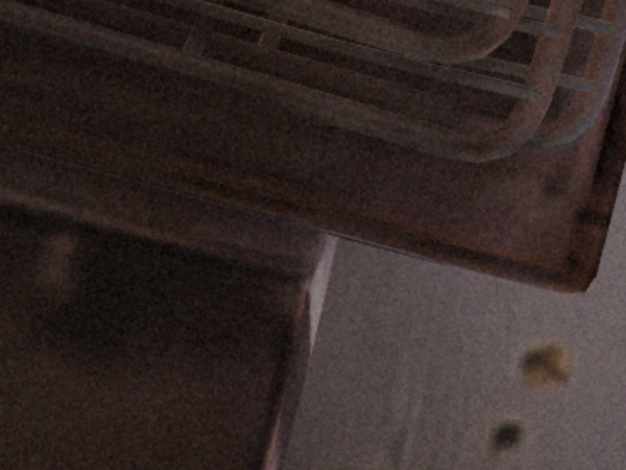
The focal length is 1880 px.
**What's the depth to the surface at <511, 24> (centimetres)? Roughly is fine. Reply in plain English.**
The distance from the camera to the surface at <511, 24> is 36 cm.

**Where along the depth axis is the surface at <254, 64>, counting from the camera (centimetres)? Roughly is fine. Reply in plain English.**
The distance between the lens and the surface at <254, 64> is 40 cm.

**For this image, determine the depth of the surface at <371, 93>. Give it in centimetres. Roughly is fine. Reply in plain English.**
From where the picture was taken, the surface at <371, 93> is about 40 cm away.

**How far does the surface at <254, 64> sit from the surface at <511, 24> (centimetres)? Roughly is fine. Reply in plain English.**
Taking depth into account, the surface at <511, 24> and the surface at <254, 64> are 7 cm apart.

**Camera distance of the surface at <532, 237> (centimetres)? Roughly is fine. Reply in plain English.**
The distance from the camera to the surface at <532, 237> comes out to 41 cm.

